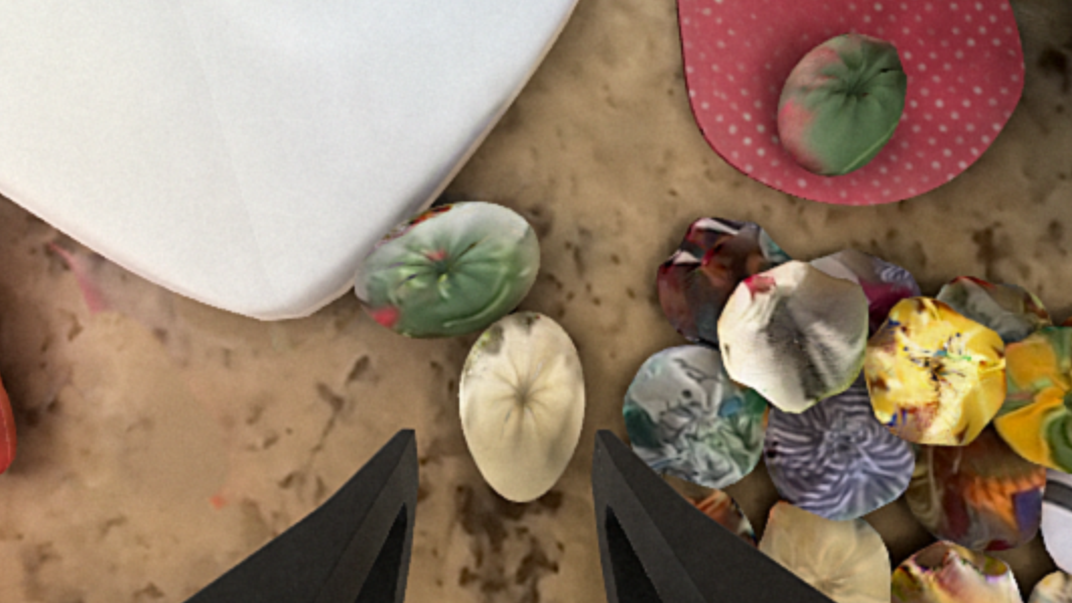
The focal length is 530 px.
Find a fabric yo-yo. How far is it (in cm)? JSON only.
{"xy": [502, 366], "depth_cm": 12.7}
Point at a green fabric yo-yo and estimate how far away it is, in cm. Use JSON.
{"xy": [861, 89], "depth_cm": 13.7}
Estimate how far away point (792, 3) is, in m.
0.152
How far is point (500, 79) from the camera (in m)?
0.132
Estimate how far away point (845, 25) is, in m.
0.152
